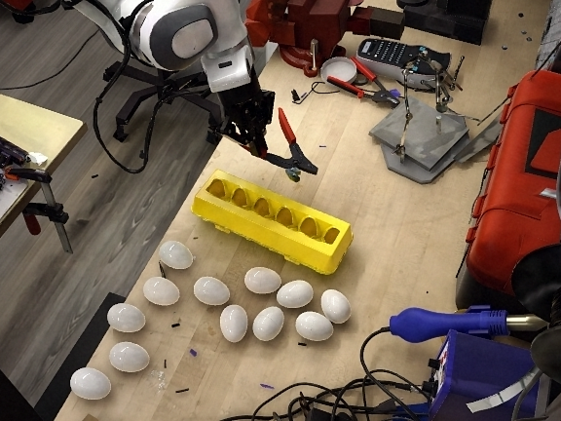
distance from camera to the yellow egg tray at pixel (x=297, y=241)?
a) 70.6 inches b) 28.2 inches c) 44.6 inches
c)

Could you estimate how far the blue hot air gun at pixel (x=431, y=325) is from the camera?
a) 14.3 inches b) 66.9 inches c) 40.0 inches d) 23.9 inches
c)

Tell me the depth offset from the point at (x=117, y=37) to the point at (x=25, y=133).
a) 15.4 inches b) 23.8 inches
a)

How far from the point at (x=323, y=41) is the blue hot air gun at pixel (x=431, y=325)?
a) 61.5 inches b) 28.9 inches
b)

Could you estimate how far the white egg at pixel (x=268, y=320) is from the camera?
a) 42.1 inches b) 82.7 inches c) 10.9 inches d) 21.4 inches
a)

